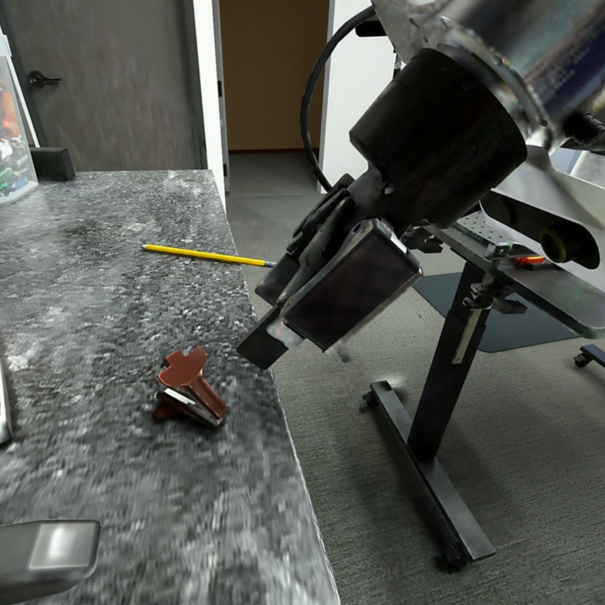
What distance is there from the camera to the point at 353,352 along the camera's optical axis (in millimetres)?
1654

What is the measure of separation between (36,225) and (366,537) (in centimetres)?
105.1

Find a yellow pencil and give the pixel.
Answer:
[213,257]

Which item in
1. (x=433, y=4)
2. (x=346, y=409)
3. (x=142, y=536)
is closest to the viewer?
(x=433, y=4)

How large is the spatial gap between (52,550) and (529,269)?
0.693 meters

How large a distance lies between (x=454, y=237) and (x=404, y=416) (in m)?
0.726

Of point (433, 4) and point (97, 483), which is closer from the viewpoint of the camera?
point (433, 4)

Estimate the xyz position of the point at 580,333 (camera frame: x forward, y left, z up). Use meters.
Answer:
(0.496, -0.376, -0.041)

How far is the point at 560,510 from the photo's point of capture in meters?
1.095

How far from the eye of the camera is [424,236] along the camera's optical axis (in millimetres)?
857

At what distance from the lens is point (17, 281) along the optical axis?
39.5 centimetres

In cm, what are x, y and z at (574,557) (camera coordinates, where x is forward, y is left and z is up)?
(98.9, -73.1, -68.3)

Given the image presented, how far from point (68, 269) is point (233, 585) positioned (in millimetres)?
384

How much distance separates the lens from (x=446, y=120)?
0.508 ft

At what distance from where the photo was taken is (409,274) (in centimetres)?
14.9

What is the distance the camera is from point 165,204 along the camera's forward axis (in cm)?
62.6

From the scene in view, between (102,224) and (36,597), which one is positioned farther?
(102,224)

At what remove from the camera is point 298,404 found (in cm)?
138.7

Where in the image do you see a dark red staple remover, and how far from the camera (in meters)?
(180, 366), 0.240 meters
